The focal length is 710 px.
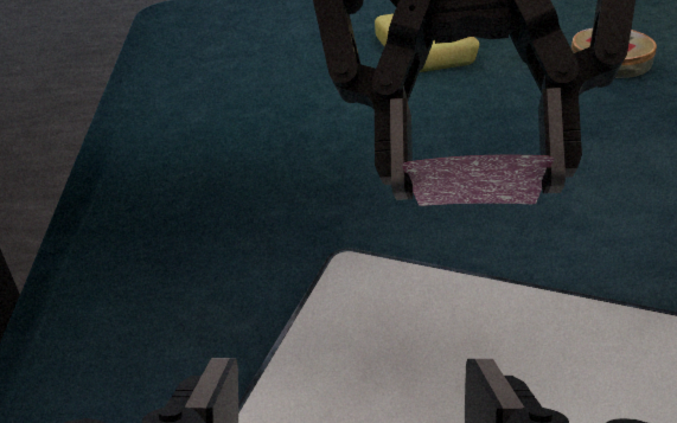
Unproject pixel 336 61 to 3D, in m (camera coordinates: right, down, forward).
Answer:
(-0.001, -0.062, 0.291)

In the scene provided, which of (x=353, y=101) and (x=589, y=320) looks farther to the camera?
(x=589, y=320)

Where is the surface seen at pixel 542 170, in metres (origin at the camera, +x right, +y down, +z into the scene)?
(0.078, -0.016, 0.271)

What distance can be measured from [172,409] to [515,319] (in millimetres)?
279

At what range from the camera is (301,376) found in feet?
1.22

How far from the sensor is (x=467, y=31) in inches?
11.79

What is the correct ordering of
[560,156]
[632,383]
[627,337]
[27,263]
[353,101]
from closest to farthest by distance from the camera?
[560,156], [353,101], [632,383], [627,337], [27,263]

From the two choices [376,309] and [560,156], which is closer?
[560,156]

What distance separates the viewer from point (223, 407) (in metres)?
0.18

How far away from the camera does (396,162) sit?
0.28m

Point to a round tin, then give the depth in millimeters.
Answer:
(640, 68), 634 millimeters

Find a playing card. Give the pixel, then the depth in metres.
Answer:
(516, 171), 0.277 metres

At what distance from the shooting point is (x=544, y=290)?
0.41 metres

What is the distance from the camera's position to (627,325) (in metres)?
0.39

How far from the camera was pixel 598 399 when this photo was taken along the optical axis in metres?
0.35

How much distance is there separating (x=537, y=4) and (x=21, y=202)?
1.77 meters

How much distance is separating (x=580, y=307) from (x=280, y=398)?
6.99 inches

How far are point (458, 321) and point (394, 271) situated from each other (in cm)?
5.5

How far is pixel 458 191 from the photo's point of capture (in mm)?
315
